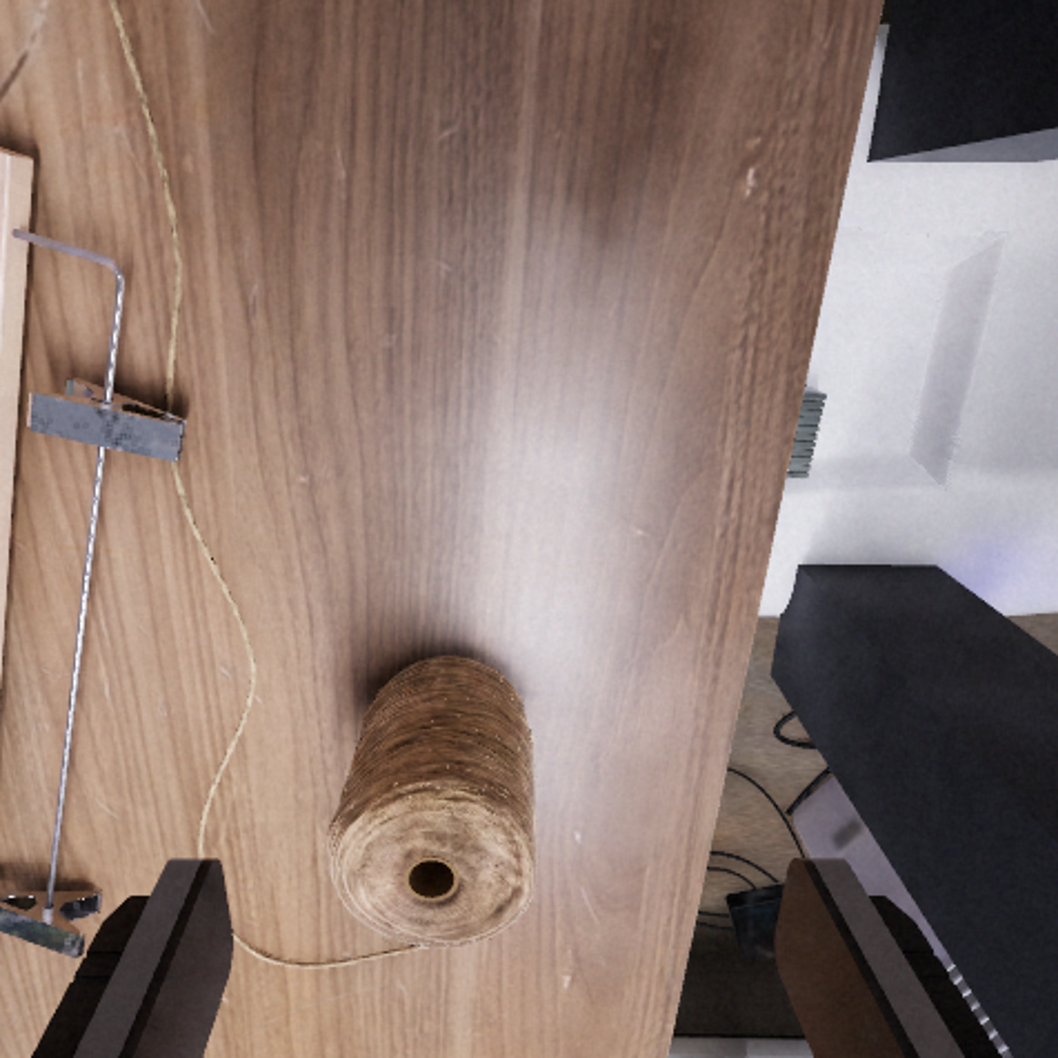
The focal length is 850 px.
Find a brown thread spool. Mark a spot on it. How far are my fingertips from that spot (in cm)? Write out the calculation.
Where the fingertips would meet: pixel (503, 876), depth ≈ 13.7 cm
Brown thread spool: pixel (421, 814), depth ≈ 26.7 cm
Ahead = object depth - fingertip depth = 26.7 - 13.7 = 13.0 cm
Right of the fingertips ≈ -2.1 cm
Down from the fingertips ≈ 2.0 cm
Distance = √(ahead² + right² + down²) = √(13.0² + (-2.1)² + 2.0²) = 13.3 cm
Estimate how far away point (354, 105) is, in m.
0.275
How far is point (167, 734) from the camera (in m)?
0.376
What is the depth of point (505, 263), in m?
0.293
